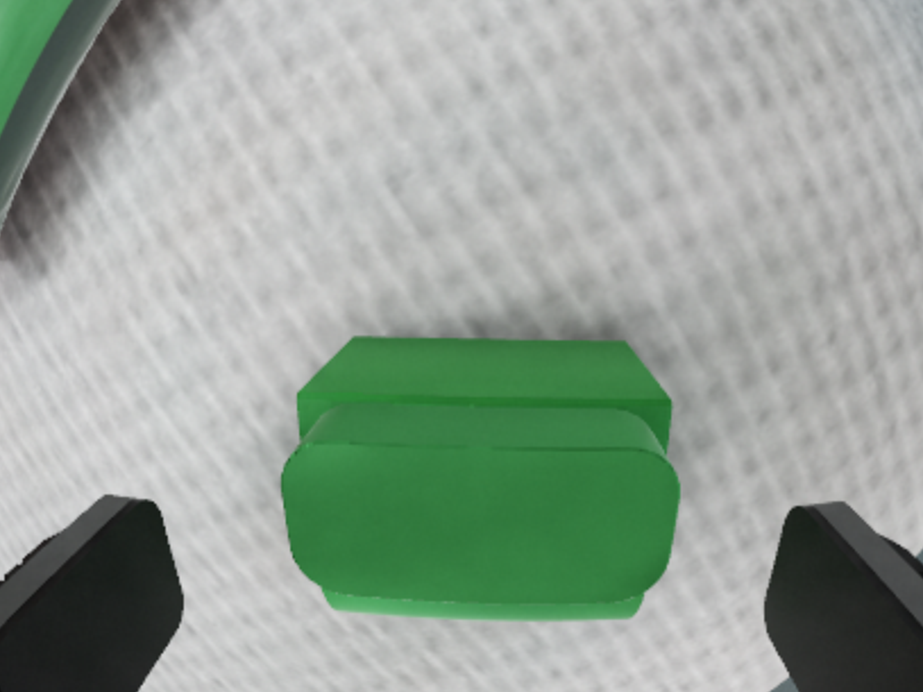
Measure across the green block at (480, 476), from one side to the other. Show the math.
True size ≈ 5.7 cm
Opposite edges: (478, 621), (483, 338)
Size in pixels = √((483 − 478)² + (621 − 338)²) = 283 px
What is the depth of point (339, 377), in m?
0.101
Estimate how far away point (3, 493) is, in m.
0.145
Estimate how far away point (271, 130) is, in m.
0.120
